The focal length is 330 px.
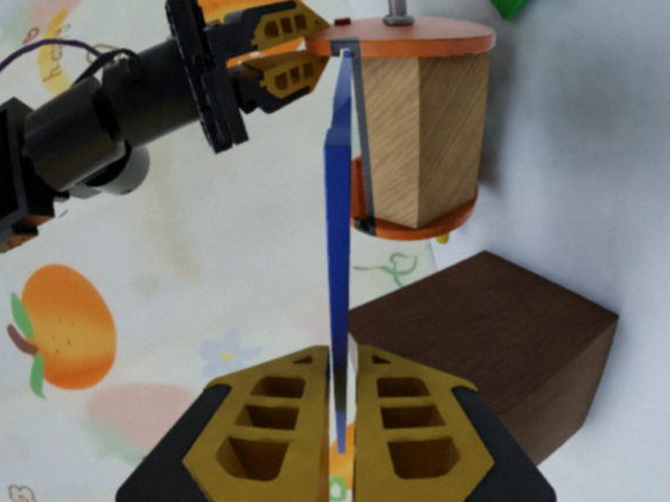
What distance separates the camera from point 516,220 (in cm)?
24.9

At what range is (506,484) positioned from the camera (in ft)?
0.107

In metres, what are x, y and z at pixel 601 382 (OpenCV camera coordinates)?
(0.213, 0.107, 0.192)

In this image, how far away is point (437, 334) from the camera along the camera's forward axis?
216 millimetres

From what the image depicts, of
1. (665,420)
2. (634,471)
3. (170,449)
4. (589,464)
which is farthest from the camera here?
(589,464)

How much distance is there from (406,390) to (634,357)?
21.5 centimetres

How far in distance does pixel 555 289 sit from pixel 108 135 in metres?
0.316

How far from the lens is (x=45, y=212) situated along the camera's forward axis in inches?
6.02

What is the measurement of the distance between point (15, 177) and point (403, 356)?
10.61 inches

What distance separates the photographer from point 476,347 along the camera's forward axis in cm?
19.2

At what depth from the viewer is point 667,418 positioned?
0.127m

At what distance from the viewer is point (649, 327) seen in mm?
142

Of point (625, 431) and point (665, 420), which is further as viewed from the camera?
point (625, 431)

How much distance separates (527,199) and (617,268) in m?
0.091

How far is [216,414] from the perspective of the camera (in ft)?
0.172

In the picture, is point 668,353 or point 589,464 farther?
point 589,464

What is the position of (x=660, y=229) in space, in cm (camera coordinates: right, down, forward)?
(18.4, -1.3, 12.4)
